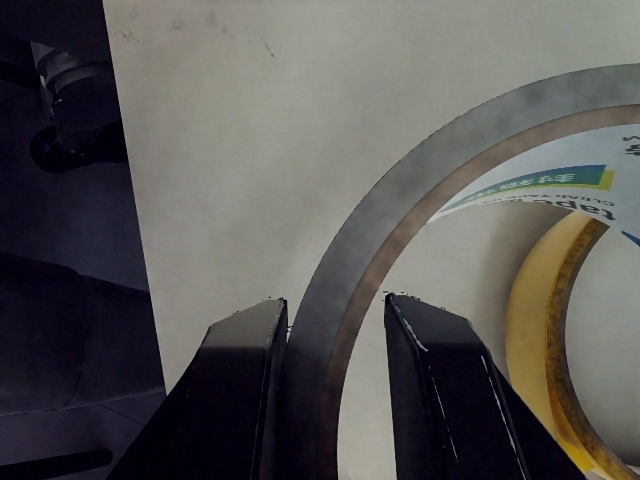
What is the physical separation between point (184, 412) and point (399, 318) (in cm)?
3.4

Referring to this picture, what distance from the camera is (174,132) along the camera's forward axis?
21.7 cm

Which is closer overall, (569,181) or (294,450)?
(294,450)

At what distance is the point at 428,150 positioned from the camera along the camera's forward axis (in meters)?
0.081

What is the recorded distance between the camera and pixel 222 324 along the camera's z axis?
0.271 feet

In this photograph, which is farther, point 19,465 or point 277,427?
point 19,465

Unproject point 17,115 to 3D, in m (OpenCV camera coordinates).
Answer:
(-0.451, -0.186, 1.031)

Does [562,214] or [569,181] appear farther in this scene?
[562,214]

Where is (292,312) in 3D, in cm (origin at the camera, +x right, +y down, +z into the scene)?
(-0.8, 2.2, 21.0)

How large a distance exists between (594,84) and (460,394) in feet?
0.136

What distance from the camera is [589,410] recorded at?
205 millimetres

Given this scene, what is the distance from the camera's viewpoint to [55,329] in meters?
0.385

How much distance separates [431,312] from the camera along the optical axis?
0.285 feet

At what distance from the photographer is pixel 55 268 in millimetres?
402

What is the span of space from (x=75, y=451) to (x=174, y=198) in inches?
34.49

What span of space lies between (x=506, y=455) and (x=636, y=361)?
0.168 meters

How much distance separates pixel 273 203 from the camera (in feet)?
0.700
